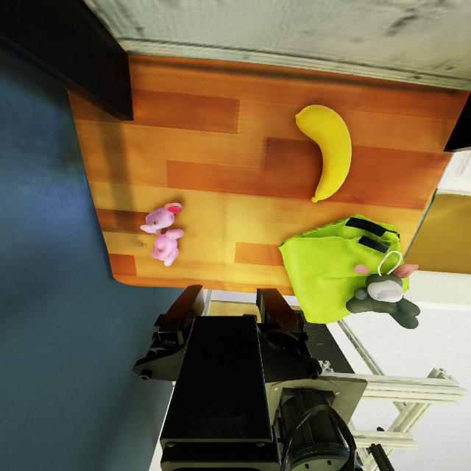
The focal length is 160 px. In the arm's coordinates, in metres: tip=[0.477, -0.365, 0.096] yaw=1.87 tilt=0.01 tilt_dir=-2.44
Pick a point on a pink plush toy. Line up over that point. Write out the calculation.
Pink plush toy: pixel (167, 246)
Where the gripper would land: (232, 256)
Offset right in the image ≈ -0.073 m
Offset up in the image ≈ 0.024 m
Image right, in the arm's axes = (cos(yaw), sin(yaw)) = (cos(1.87), sin(1.87)) = (-0.295, 0.956)
Image up, in the arm's axes = (-sin(yaw), cos(yaw)) = (-0.956, -0.295)
Move = offset right × image right + offset up × image up = -0.073 × (-0.295, 0.956) + 0.024 × (-0.956, -0.295) = (-0.001, -0.077) m
Goal = tip + move = (0.477, -0.365) + (-0.001, -0.077) = (0.476, -0.442) m
Length of the move = √((-0.001)² + (-0.077)²) = 0.077 m
Lined up to begin with (within 0.02 m)? 0.077 ≥ 0.02, so no
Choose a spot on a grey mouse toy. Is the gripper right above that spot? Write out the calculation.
Grey mouse toy: pixel (387, 288)
Where the gripper would land: (232, 256)
Offset right in the image ≈ 0.170 m
Offset up in the image ≈ -0.016 m
Image right, in the arm's axes = (cos(yaw), sin(yaw)) = (cos(1.87), sin(1.87)) = (-0.295, 0.956)
Image up, in the arm's axes = (-sin(yaw), cos(yaw)) = (-0.956, -0.295)
Move = offset right × image right + offset up × image up = 0.170 × (-0.295, 0.956) + (-0.016) × (-0.956, -0.295) = (-0.035, 0.167) m
Goal = tip + move = (0.477, -0.365) + (-0.035, 0.167) = (0.442, -0.198) m
Length of the move = √((-0.035)² + 0.167²) = 0.171 m
Lined up (within 0.02 m)? 0.171 ≥ 0.02, so no
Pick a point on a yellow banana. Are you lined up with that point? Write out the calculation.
Yellow banana: pixel (333, 141)
Where the gripper would land: (232, 256)
Offset right in the image ≈ 0.092 m
Offset up in the image ≈ 0.129 m
Image right, in the arm's axes = (cos(yaw), sin(yaw)) = (cos(1.87), sin(1.87)) = (-0.295, 0.956)
Image up, in the arm's axes = (-sin(yaw), cos(yaw)) = (-0.956, -0.295)
Move = offset right × image right + offset up × image up = 0.092 × (-0.295, 0.956) + 0.129 × (-0.956, -0.295) = (-0.150, 0.050) m
Goal = tip + move = (0.477, -0.365) + (-0.150, 0.050) = (0.327, -0.315) m
Length of the move = √((-0.150)² + 0.050²) = 0.158 m
Lined up (within 0.02 m)? 0.158 ≥ 0.02, so no
